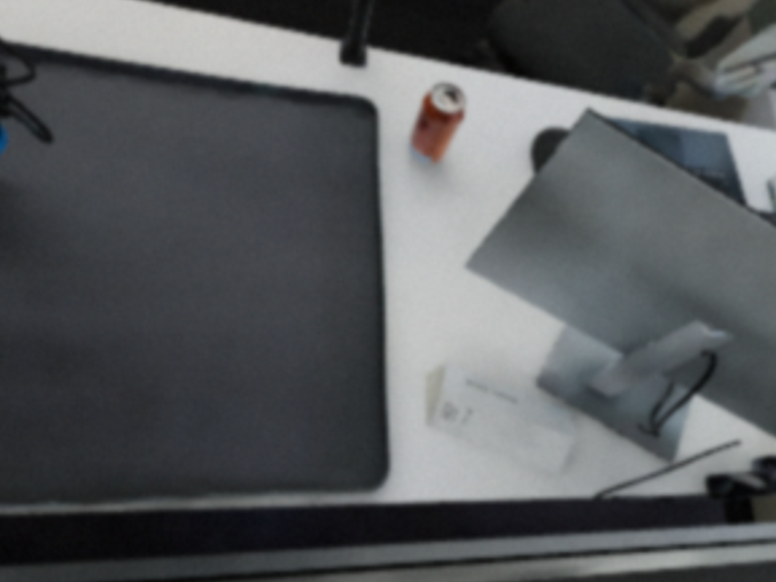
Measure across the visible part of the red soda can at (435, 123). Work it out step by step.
Real size ~ 12.1 cm
Edges: (418, 158), (454, 86)
Size in pixels = sqrt((454 - 418)**2 + (158 - 86)**2) = 80 px
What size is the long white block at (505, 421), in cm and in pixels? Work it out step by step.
Real size ~ 22.6 cm
Edges: (425, 389), (571, 447)
Size in pixels = sqrt((571 - 425)**2 + (447 - 389)**2) = 157 px
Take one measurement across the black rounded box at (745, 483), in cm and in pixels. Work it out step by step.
Real size ~ 10.0 cm
Edges: (706, 487), (772, 482)
Size in pixels = sqrt((772 - 706)**2 + (487 - 482)**2) = 66 px
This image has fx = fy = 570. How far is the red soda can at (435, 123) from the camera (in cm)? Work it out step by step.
Depth = focal length * real size / size in pixels = 570 * 12.1 / 80 = 86.2 cm
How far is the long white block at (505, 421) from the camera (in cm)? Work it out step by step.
Depth = focal length * real size / size in pixels = 570 * 22.6 / 157 = 82.1 cm
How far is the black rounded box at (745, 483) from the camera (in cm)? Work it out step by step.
Depth = focal length * real size / size in pixels = 570 * 10.0 / 66 = 86.4 cm
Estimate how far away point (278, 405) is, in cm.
73.9
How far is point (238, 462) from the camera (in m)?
0.70
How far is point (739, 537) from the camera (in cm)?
105.6
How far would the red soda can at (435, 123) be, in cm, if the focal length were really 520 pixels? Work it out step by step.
Depth = focal length * real size / size in pixels = 520 * 12.1 / 80 = 78.7 cm
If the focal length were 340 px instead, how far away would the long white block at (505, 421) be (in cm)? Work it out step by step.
Depth = focal length * real size / size in pixels = 340 * 22.6 / 157 = 48.9 cm
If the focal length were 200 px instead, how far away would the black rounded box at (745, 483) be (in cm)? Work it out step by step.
Depth = focal length * real size / size in pixels = 200 * 10.0 / 66 = 30.3 cm
